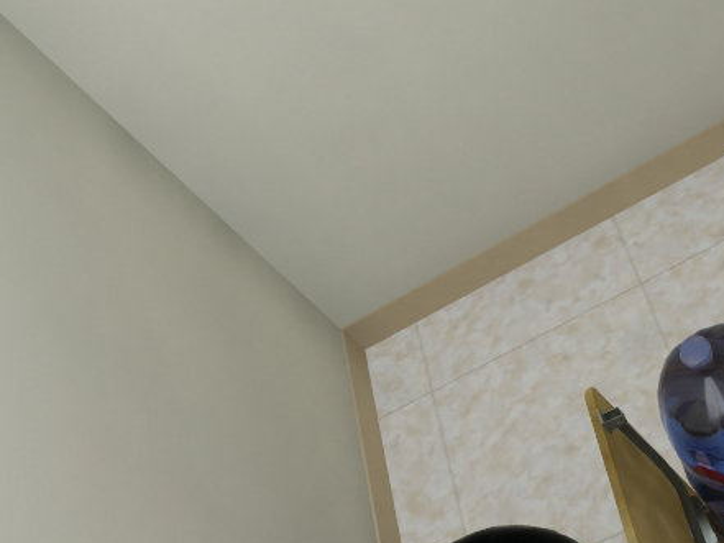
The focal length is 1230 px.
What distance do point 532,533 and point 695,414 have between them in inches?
17.37

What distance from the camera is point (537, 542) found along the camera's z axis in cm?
239.5

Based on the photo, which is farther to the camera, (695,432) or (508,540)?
(508,540)

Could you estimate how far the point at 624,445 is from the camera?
205.0cm

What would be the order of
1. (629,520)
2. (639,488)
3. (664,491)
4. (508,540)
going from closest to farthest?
(629,520)
(639,488)
(664,491)
(508,540)

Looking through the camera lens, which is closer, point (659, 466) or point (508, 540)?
point (659, 466)

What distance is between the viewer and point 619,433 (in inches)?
81.10

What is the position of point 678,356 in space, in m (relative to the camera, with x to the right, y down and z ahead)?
(0.587, 0.158, 2.260)

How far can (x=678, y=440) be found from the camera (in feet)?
7.311

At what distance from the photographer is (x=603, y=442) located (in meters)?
1.970

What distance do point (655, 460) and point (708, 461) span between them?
0.149m

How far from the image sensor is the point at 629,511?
1881 millimetres

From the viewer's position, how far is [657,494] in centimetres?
207.8

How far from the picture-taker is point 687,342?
217.8cm

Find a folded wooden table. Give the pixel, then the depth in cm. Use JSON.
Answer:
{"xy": [670, 517], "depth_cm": 207.8}

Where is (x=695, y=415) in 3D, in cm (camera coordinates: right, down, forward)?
(59.6, 25.8, 217.8)

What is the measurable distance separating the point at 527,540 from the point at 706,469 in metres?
0.392

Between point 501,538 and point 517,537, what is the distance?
1.28 inches
